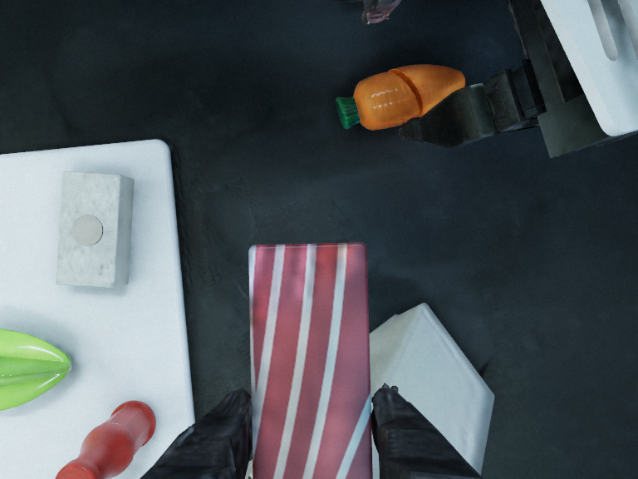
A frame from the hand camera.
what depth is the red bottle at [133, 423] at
0.265 m

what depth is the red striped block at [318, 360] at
0.094 m

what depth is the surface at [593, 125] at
0.132 m

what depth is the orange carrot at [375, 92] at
0.265 m

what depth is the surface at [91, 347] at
0.290 m

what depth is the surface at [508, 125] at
0.155 m

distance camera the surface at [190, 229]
0.298 m

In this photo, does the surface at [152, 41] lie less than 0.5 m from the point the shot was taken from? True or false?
true

